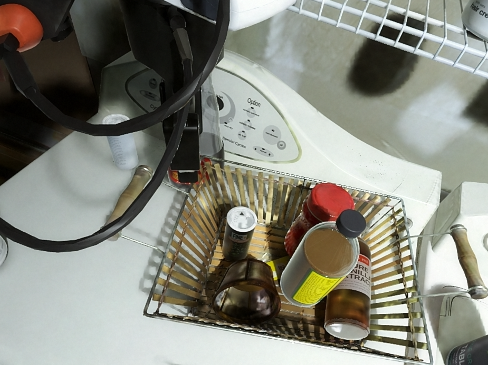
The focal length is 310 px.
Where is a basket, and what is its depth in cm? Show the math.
Pixel: (463, 250)
Opposite edges: (171, 235), (487, 291)
Span in pixels = sqrt((487 - 171)^2 + (291 - 235)^2) = 321 px
Actual span: about 39.2 cm
Depth = focal length * actual span / span in pixels = 310 * 39.2 / 321 = 37.9 cm
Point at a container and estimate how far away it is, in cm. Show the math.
Pixel: (305, 285)
Opposite edges: (296, 248), (339, 282)
Span in pixels = sqrt((339 - 296)^2 + (282 - 248)^2) = 55 px
Actual span: about 6.6 cm
Depth = focal length * actual span / span in pixels = 310 * 6.6 / 55 = 37.2 cm
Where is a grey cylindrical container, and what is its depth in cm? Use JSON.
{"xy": [129, 158], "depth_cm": 54.6}
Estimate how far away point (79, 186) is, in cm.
52.5
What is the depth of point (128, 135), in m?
0.513
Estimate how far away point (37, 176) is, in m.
0.521
